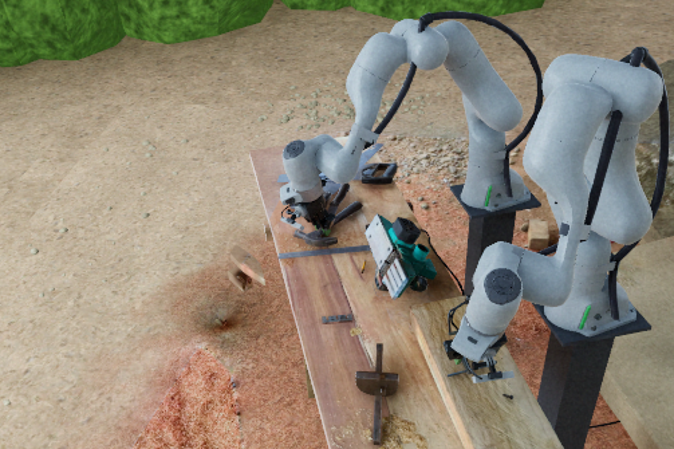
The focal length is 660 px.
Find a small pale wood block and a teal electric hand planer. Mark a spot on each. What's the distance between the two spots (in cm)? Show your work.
Small pale wood block: pixel (539, 225), depth ≈ 318.0 cm
Teal electric hand planer: pixel (409, 259), depth ≈ 179.9 cm
Difference across the image ≈ 87.6 cm
Depth difference = 318.0 - 179.9 = 138.1 cm
Total distance = √(difference across the image² + depth difference²) = √(87.6² + 138.1²) = 163.5 cm
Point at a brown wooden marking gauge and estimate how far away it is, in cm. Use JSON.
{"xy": [367, 385], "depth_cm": 156.1}
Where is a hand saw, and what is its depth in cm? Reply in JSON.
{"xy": [370, 169], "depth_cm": 240.6}
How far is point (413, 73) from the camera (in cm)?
179.5
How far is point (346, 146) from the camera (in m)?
1.83
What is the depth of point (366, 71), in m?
1.80
